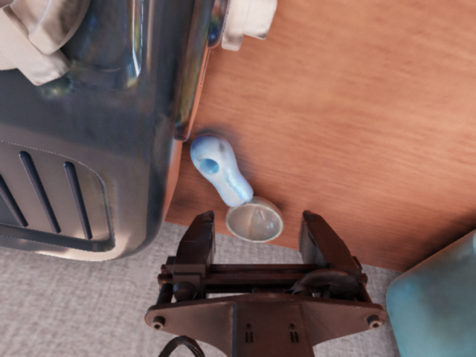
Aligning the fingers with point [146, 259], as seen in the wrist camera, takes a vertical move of 3 centimetres down.
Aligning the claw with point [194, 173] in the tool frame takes 4 centimetres left and 3 centimetres up.
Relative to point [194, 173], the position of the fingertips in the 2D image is lower.
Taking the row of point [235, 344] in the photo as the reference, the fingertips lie above it.
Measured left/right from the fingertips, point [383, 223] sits 9 centimetres right.
